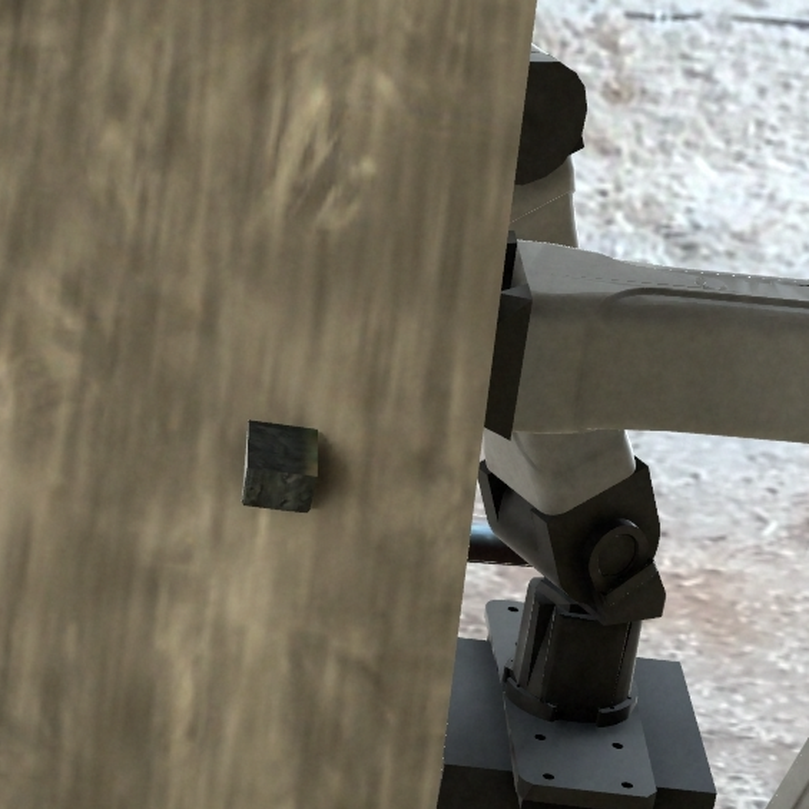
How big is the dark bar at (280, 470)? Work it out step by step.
True size ≈ 2.9 cm
Edge pixels: (277, 509), (284, 425)
Apparent size = √((284 − 277)² + (509 − 425)²) = 84 px
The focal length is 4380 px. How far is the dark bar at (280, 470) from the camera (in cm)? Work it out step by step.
Depth = focal length × true size ÷ apparent size = 4380 × 2.9 ÷ 84 = 151.2 cm
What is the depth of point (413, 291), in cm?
149.0
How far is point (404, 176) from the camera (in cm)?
148.7
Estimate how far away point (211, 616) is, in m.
1.49
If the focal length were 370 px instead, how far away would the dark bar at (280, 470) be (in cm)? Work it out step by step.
Depth = focal length × true size ÷ apparent size = 370 × 2.9 ÷ 84 = 12.8 cm
